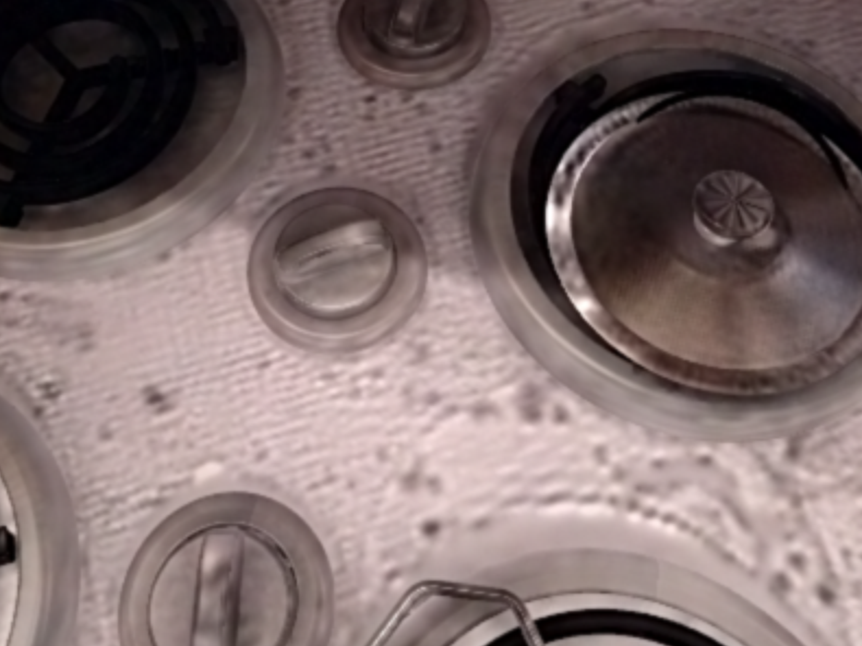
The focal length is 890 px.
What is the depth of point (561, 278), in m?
0.243
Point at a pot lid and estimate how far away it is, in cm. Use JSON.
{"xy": [686, 232], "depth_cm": 24.4}
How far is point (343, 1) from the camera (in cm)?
32.1
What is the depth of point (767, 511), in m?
0.230
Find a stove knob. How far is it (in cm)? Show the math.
Location: (206, 599)
Edge pixels: (156, 576), (286, 641)
Apparent size = √((286 − 156)² + (641 − 576)²) = 145 px
True size ≈ 3.5 cm
Depth = focal length × true size ÷ apparent size = 890 × 3.5 ÷ 145 = 21.5 cm
